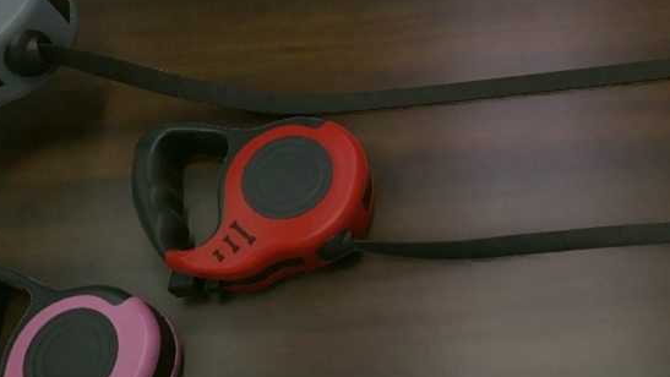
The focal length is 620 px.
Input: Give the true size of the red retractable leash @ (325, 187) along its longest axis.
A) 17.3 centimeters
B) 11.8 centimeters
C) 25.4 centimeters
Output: B
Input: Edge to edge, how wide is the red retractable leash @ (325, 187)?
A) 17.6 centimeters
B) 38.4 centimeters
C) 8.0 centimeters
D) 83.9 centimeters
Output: C
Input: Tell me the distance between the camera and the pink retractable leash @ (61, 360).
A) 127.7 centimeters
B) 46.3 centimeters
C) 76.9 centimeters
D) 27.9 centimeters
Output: D
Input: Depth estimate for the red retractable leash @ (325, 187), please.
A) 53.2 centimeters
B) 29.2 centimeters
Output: B
